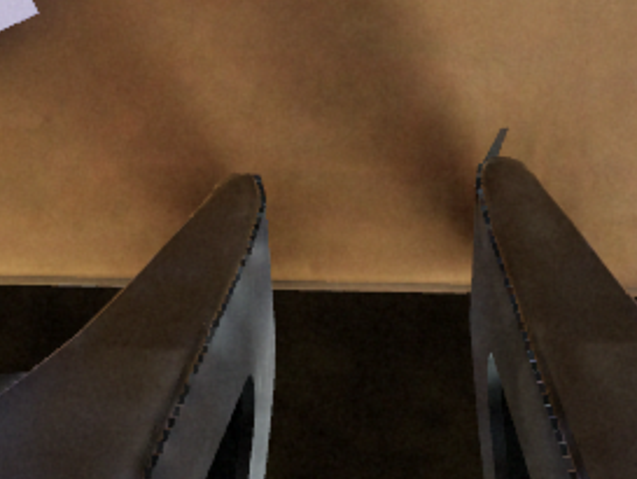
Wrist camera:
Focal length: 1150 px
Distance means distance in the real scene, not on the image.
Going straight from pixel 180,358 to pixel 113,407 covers 0.7 cm.
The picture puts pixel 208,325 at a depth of 7.7 cm.
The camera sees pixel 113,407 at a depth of 6.6 cm.
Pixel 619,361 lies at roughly 6.8 cm from the camera.
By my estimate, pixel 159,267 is 8.5 cm from the camera.
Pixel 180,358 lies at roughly 7.2 cm from the camera.
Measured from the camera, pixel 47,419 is 6.5 cm away.
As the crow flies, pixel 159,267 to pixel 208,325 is 1.0 cm.
